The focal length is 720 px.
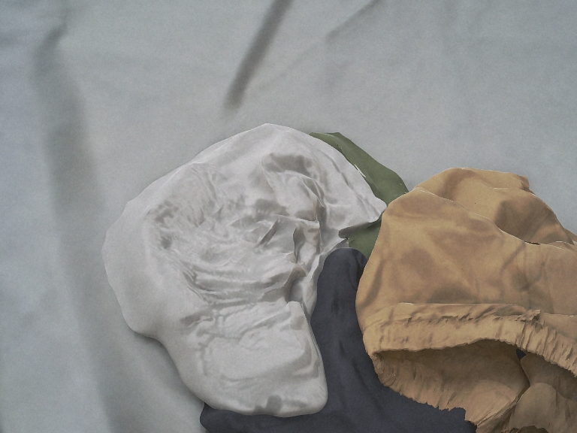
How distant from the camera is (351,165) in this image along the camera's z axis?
2.652 feet

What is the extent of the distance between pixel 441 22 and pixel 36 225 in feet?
1.934

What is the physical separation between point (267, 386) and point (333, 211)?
0.210 metres

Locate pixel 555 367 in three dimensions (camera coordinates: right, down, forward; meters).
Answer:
(0.222, 0.125, 0.597)

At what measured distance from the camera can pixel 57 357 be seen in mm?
676

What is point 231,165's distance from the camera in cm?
77.1

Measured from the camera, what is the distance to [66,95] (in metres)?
0.837

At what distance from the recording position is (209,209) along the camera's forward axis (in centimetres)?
74.5

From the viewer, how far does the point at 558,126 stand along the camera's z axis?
0.900 metres

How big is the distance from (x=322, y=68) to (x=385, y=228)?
11.63 inches

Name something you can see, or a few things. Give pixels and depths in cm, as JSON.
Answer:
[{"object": "olive green garment", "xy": [385, 184], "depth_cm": 81.6}, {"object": "white crumpled garment", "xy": [256, 243], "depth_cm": 72.0}]

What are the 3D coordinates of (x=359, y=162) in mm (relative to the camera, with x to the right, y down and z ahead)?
(81, -61, 817)

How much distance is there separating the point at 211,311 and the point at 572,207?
1.451 feet

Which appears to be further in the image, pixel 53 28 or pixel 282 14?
pixel 282 14

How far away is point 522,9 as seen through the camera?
3.323 ft

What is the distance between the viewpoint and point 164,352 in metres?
0.696

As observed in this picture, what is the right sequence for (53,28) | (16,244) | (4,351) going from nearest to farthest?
(4,351), (16,244), (53,28)

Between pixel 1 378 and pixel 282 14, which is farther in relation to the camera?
pixel 282 14
